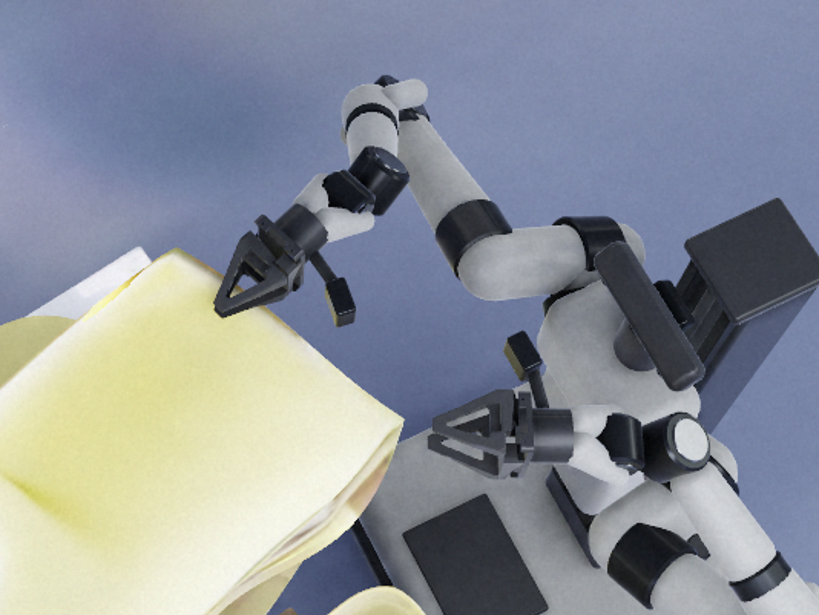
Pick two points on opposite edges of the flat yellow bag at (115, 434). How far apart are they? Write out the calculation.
Actual size ~ 33.1 cm
Edges: (41, 348), (249, 590)
Size in pixels = sqrt((249 - 41)**2 + (590 - 348)**2) = 319 px
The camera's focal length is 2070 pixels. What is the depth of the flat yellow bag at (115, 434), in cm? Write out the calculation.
Distance from the camera = focal length * actual size / size in pixels = 2070 * 33.1 / 319 = 214.8 cm
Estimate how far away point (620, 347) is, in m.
2.398
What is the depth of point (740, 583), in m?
2.167
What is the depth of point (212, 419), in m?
2.170
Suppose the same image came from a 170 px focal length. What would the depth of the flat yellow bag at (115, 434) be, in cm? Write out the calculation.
Distance from the camera = focal length * actual size / size in pixels = 170 * 33.1 / 319 = 17.6 cm
